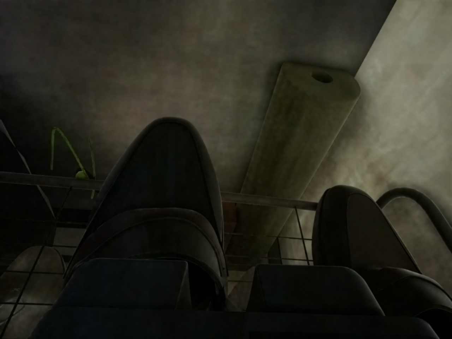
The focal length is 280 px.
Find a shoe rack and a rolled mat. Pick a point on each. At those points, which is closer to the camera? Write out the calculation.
Shoe rack: pixel (46, 179), depth ~ 32.8 cm
Rolled mat: pixel (310, 118), depth ~ 45.4 cm
Compare the depths: 32.8 < 45.4
Closer to the camera: shoe rack
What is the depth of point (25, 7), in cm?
41.4
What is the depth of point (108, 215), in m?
0.192
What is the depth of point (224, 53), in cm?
47.7
